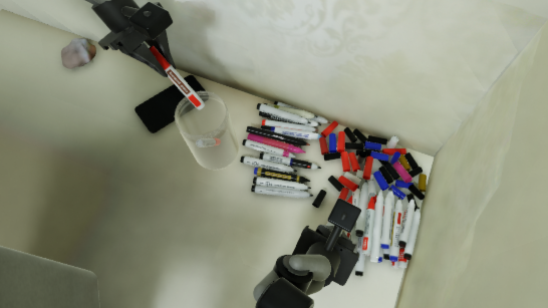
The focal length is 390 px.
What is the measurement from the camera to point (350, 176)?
0.828 metres

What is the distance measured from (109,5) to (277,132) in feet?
1.415

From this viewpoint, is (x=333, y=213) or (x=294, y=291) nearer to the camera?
(x=294, y=291)

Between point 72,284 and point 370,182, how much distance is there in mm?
568

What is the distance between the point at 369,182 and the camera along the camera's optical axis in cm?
82.3

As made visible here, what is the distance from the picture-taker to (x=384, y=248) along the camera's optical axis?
0.758 m

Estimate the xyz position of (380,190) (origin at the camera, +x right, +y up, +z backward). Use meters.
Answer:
(0.224, -0.076, -0.800)

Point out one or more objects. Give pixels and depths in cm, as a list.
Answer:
- clear plastic jar (220, 138): 74.3 cm
- board pen (174, 76): 66.3 cm
- marker (360, 225): 76.7 cm

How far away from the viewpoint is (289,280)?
1.762ft

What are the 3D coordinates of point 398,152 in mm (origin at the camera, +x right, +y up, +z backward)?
(270, 2, -822)

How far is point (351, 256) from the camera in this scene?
632 millimetres

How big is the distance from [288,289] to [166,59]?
42.5 cm

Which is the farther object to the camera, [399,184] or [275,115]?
[275,115]

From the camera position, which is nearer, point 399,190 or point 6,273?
point 6,273

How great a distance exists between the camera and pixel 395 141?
83.0 cm

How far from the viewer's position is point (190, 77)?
0.960 meters

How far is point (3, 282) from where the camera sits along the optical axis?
17.10 inches

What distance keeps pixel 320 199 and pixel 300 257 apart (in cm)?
26.7
